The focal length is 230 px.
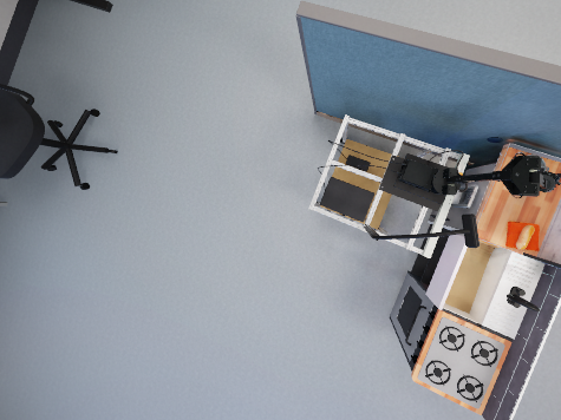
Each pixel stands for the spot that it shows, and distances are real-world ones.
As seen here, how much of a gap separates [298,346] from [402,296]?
758 millimetres

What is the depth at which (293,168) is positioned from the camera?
1.550 meters

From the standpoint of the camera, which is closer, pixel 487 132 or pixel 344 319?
pixel 487 132

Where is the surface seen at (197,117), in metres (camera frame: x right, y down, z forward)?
(-0.602, -0.712, 1.710)

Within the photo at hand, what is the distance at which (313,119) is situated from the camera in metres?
1.490

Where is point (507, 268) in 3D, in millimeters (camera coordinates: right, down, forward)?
(908, 226, 853)

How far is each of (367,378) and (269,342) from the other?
66.0cm

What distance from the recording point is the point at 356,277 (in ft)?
4.905

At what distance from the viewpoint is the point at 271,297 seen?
1.654m

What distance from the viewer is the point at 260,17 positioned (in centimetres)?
153.4

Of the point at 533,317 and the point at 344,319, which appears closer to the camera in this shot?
the point at 533,317

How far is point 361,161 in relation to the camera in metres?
1.314

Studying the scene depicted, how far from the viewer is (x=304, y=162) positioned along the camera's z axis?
1.528 meters

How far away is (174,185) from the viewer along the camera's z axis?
70.61 inches

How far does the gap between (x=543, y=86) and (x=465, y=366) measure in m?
1.042

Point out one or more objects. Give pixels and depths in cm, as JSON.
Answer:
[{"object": "orange cloth", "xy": [516, 230], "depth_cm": 82.8}, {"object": "oven door", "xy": [404, 314], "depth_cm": 127.1}]

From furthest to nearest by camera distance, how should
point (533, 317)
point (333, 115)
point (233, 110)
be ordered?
point (233, 110)
point (333, 115)
point (533, 317)

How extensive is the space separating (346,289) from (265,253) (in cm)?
59.2
